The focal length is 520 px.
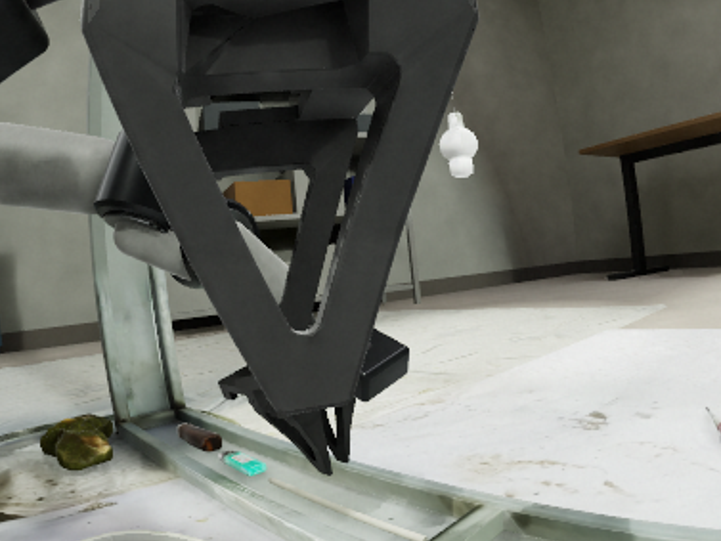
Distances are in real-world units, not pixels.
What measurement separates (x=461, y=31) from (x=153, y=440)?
68.6 centimetres

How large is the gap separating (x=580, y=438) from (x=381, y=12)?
1.837 feet

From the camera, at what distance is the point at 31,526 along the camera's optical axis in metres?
0.414

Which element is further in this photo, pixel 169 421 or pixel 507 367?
pixel 507 367

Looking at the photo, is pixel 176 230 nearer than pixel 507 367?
Yes

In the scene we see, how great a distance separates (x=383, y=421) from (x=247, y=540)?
0.342 metres

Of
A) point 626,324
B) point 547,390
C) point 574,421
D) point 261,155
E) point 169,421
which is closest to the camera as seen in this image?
point 261,155

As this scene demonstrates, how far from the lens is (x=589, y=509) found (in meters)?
0.366

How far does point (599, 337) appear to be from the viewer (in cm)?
111.2

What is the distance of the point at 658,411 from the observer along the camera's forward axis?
555 millimetres

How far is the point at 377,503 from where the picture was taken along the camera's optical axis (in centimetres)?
44.3

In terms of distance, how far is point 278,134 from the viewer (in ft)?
0.544

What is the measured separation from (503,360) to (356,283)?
0.985 meters

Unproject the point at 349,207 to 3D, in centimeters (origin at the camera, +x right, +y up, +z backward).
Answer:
(-0.2, 1.1, -9.4)

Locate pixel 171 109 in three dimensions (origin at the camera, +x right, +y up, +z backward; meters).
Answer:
(-0.029, 0.024, -0.074)

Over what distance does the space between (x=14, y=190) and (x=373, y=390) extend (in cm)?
27.8

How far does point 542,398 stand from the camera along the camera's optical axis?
0.711m

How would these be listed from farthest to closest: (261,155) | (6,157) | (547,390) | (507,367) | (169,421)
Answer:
1. (507,367)
2. (169,421)
3. (547,390)
4. (6,157)
5. (261,155)

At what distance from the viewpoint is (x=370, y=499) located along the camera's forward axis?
453mm

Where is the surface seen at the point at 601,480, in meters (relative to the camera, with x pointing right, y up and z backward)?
(0.215, -0.192, -0.413)

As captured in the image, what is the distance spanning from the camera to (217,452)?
2.096 feet

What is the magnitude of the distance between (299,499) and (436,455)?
167mm

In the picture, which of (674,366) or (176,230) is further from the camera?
(674,366)
